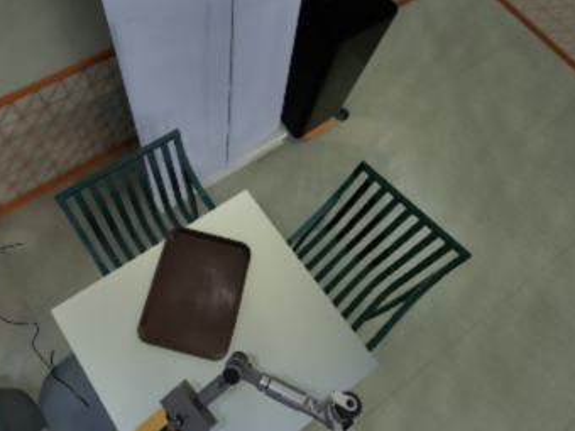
- Find the real distance, not the image one, between the green chair near [396, 198] and the brown tray near [208, 298]. Give it in m.
- about 0.80 m
- Report the point-to-point distance between point [244, 369] and point [235, 288]. Give it in m.
- about 0.39 m
- Looking at this photo, what's the depth of the brown tray near [208, 298]? Give it in m.
- about 1.50 m
- I'd like the distance from the camera to the green chair near [396, 198]. Give it in m.
- about 1.76 m
- Is point [242, 364] further away from the camera than point [173, 316]? Reply YES or NO.
- NO
- does point [244, 369] sit further than 0.48 m away from the lens
Reply YES or NO.
- YES
- is point [235, 288] further away than 4 m from cam
Reply YES or NO.
- NO
- From where this photo was taken, how far away is point [168, 208]? Give it in m.
- about 1.92 m
